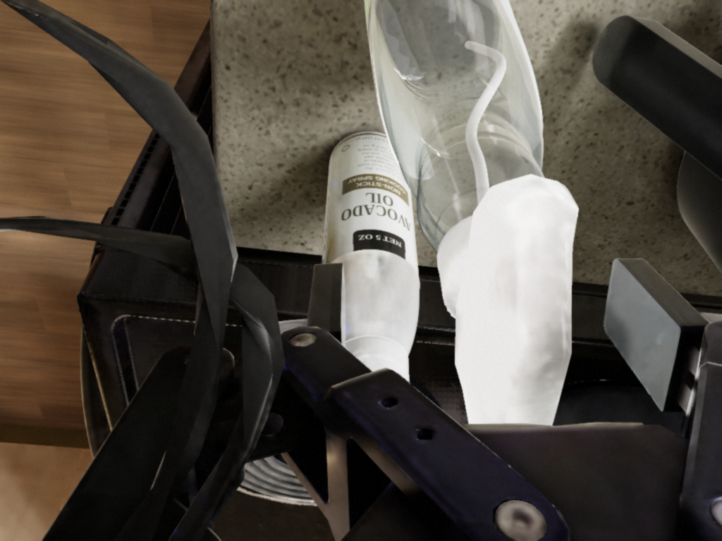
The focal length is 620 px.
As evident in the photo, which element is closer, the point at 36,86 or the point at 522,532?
the point at 522,532

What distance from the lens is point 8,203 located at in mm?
1510

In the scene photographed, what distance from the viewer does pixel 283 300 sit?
1.430 ft

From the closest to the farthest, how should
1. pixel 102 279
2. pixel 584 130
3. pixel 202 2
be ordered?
pixel 584 130
pixel 102 279
pixel 202 2

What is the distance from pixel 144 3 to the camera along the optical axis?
3.910 ft

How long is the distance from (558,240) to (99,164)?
1471 millimetres

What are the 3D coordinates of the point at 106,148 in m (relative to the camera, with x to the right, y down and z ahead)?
(-0.576, -0.277, 1.406)

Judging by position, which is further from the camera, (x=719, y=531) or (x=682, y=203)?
(x=682, y=203)

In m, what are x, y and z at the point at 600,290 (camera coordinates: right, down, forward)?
(0.189, 0.016, 0.489)

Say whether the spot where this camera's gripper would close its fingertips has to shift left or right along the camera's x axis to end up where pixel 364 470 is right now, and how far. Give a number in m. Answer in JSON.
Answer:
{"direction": "left", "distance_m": 0.030}

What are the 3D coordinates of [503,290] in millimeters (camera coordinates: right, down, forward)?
(32, 4, 138)

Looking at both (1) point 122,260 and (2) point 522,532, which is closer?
(2) point 522,532

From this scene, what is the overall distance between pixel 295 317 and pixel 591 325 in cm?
21.7

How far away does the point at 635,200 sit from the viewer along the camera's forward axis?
439mm

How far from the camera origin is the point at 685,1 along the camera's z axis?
34.8cm

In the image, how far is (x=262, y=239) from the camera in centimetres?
46.4

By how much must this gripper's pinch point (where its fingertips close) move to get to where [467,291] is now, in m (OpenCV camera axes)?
(-0.003, 0.002, -0.011)

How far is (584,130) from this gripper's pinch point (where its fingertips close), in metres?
0.275

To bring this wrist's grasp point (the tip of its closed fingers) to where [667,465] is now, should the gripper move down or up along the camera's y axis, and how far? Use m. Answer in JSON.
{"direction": "down", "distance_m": 0.024}

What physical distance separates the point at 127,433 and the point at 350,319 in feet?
0.647

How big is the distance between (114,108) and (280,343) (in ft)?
4.655

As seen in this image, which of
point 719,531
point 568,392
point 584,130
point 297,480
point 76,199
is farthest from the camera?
point 76,199

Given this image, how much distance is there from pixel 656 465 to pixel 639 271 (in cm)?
7.3

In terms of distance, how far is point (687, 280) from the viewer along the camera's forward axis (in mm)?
491

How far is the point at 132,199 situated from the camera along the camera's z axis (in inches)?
19.54

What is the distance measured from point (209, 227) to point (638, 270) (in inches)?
4.83

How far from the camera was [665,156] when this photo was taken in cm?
41.5
